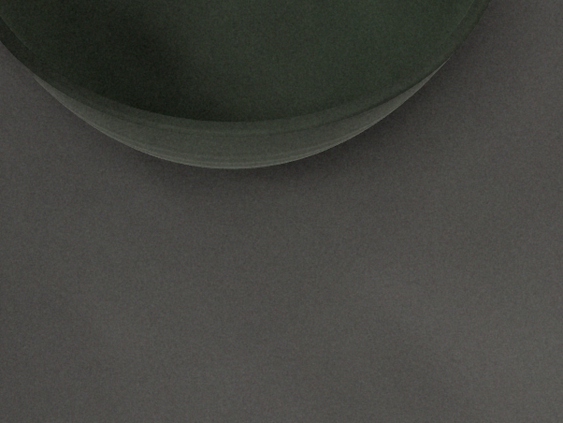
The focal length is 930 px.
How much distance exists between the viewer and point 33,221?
0.821 ft

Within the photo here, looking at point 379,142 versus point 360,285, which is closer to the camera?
point 360,285

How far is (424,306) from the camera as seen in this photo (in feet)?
0.81

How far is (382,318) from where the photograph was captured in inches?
9.57

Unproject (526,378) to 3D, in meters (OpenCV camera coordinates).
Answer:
(0.061, 0.042, 0.238)

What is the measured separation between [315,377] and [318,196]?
0.169 ft

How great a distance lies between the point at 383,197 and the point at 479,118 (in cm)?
3.9

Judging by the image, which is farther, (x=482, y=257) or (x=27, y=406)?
(x=482, y=257)

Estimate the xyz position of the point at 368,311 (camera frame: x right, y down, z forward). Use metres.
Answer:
(0.022, 0.026, 0.244)

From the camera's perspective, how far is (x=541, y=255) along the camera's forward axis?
0.833 feet

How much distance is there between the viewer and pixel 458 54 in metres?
0.28

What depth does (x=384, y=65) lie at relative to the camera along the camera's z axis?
261 mm

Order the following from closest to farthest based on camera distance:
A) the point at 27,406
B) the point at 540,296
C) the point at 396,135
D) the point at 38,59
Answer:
1. the point at 38,59
2. the point at 27,406
3. the point at 540,296
4. the point at 396,135

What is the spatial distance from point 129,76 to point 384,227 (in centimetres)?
8.4

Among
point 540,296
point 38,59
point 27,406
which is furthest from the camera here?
point 540,296

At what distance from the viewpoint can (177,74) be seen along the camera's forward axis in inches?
10.52

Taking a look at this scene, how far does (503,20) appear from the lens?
29.0 cm

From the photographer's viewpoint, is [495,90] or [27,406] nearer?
[27,406]

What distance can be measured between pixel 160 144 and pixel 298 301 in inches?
2.37

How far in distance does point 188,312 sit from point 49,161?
0.199 ft

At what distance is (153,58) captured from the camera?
0.883 feet

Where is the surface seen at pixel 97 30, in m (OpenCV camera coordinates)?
(-0.054, -0.053, 0.268)

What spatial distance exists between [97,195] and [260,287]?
0.05 metres
